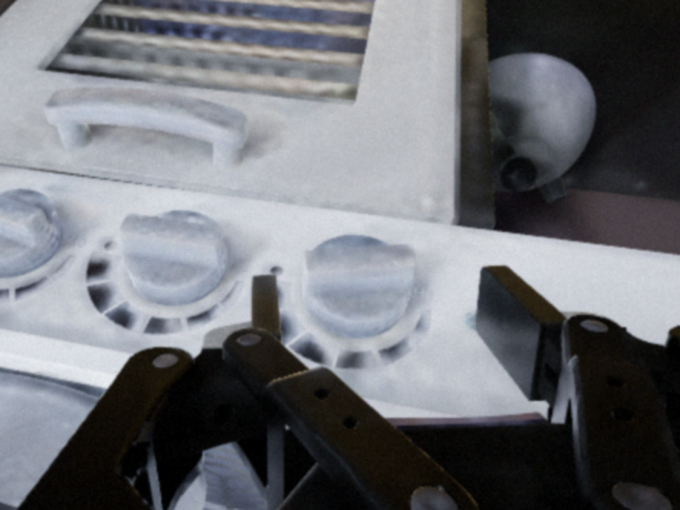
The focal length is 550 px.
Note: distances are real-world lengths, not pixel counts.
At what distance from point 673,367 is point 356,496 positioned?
0.081m

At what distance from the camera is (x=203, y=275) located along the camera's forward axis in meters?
0.197

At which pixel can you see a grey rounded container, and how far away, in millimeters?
[553,94], 499 millimeters

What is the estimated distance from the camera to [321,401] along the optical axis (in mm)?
90

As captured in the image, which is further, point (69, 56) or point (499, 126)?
point (499, 126)

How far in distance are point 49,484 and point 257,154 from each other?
0.694 ft

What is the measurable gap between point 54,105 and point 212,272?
0.399 feet

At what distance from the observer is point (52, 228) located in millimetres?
207

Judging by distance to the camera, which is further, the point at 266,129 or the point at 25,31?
the point at 25,31

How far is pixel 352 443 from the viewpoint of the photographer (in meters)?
0.081

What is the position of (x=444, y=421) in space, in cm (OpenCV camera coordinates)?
(1.7, 2.8, 9.8)

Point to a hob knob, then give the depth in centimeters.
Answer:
(347, 284), 19.8 centimeters

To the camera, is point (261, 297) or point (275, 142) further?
point (275, 142)

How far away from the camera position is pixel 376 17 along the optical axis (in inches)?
14.18

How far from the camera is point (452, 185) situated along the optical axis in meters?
0.266

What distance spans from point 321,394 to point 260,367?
0.018 meters

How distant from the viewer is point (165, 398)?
98 mm

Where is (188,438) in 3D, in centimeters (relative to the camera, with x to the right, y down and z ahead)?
(-3.2, 3.8, 11.1)

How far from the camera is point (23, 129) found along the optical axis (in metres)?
0.267
